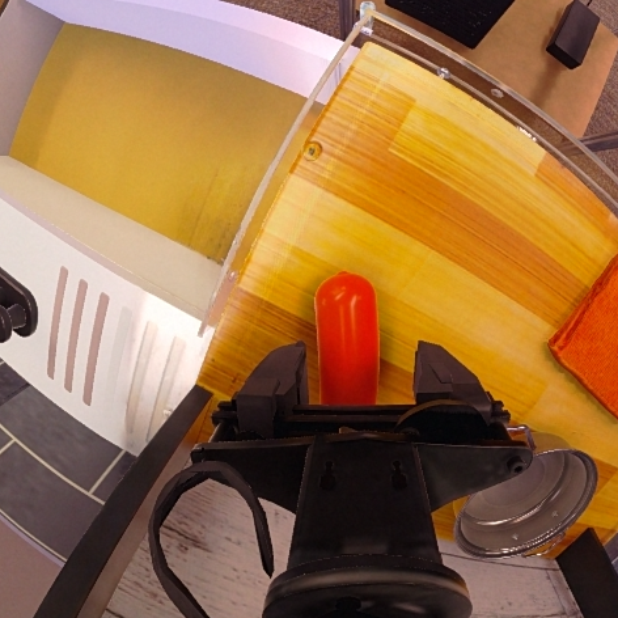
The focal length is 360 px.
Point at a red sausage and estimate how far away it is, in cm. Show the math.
Position in the image: (355, 384)
Endpoints: (317, 339), (379, 336)
Size in the image = sqrt((379 - 317)^2 + (339 - 336)^2) = 62 px
Physical size ≈ 2.7 cm
Distance = focal length * physical size / size in the image = 360 * 2.7 / 62 = 15.7 cm
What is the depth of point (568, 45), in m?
0.386
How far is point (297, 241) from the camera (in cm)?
16.2
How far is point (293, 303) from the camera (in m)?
0.170
